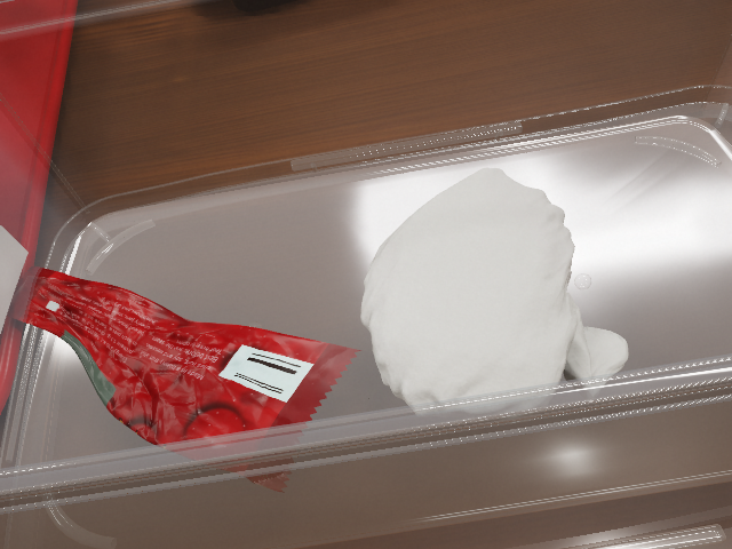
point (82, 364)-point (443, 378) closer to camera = point (443, 378)
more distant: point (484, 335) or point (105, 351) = point (105, 351)
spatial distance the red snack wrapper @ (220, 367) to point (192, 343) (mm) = 17
